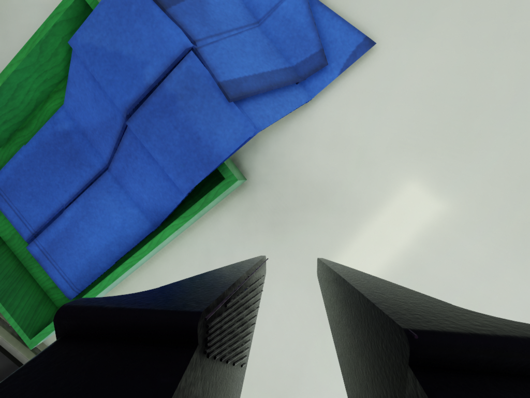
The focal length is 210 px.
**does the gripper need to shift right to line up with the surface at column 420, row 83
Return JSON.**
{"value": true}

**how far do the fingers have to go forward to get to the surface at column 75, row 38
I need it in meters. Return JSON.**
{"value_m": 0.064}

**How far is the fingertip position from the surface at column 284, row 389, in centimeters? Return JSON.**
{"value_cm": 21.5}

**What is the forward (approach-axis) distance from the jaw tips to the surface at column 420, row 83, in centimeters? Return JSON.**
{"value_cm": 10.9}

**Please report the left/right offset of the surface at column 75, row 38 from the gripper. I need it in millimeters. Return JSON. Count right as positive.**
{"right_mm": -179}

